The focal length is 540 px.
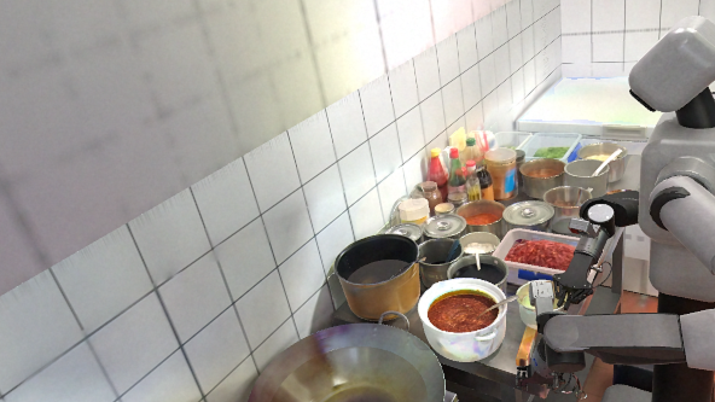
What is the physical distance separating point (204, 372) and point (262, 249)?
300 mm

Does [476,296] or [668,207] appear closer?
[668,207]

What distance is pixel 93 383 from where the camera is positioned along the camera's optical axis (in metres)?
0.983

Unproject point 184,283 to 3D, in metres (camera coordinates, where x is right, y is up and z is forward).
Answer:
(-0.357, -0.169, 1.115)

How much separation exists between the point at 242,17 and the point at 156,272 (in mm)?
556

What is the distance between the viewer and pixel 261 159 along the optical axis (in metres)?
1.244

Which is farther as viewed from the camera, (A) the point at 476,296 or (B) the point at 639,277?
(B) the point at 639,277

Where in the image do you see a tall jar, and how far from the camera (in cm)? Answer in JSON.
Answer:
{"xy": [503, 165], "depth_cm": 183.7}

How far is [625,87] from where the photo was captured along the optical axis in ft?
8.341

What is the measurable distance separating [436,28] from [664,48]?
908mm

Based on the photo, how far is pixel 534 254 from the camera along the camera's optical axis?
1.449 m

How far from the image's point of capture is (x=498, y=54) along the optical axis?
221.1 centimetres

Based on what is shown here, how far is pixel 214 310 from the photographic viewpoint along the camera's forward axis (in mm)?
1189

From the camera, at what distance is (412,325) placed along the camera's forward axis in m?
1.420

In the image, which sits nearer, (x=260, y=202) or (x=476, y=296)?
(x=260, y=202)

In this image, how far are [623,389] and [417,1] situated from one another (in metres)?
1.406

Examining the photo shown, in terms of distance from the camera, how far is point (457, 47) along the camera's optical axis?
1926 mm

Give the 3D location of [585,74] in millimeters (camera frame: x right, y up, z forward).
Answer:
(1178, 656, 2823)
